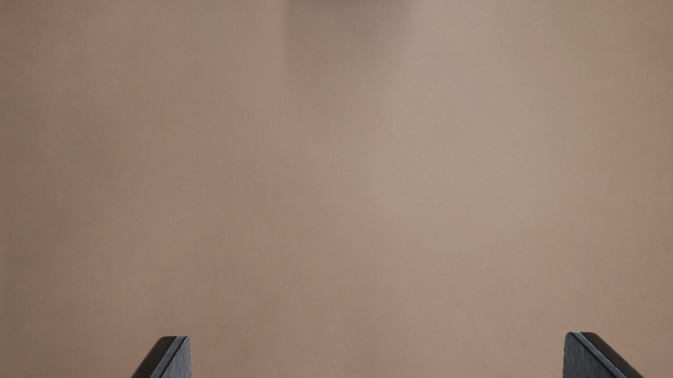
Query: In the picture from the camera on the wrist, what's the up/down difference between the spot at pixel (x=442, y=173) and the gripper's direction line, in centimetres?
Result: Up by 2.1 cm.
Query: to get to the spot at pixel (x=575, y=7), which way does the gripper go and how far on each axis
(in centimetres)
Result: Right by 13.0 cm / up by 11.2 cm / forward by 24.8 cm.
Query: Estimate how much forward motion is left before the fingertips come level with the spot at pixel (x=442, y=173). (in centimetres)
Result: 19.4 cm.
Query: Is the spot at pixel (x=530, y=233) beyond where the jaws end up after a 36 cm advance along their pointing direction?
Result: No.
